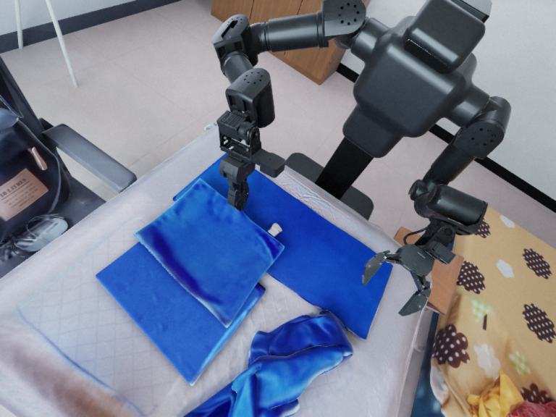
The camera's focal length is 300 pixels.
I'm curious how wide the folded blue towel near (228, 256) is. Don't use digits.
Three hundred thirty-two millimetres
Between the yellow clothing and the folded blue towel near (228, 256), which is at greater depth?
The yellow clothing
